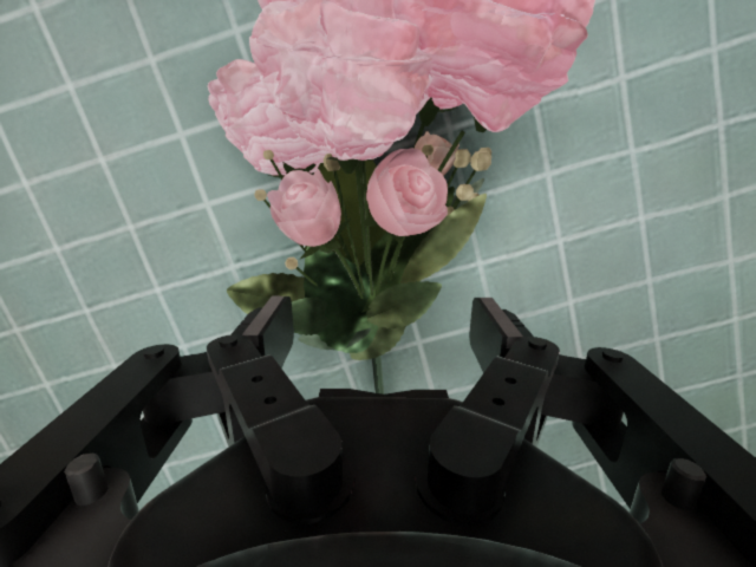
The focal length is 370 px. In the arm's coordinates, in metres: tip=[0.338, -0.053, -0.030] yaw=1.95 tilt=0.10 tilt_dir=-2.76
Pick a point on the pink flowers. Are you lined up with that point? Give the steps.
Pink flowers: pixel (365, 267)
Where the gripper would land: (381, 296)
Error right in the image ≈ -0.007 m
Error up in the image ≈ 0.015 m
Image right, in the arm's axes = (cos(yaw), sin(yaw)) = (cos(1.95), sin(1.95)) = (-0.370, 0.929)
Image up, in the arm's axes = (-sin(yaw), cos(yaw)) = (-0.929, -0.370)
Move = error right × image right + error up × image up = -0.007 × (-0.370, 0.929) + 0.015 × (-0.929, -0.370) = (-0.011, -0.012) m
Goal = tip + move = (0.338, -0.053) + (-0.011, -0.012) = (0.327, -0.065) m
Length of the move = √((-0.011)² + (-0.012)²) = 0.016 m
Lined up (within 0.02 m)? 0.016 < 0.02, so yes
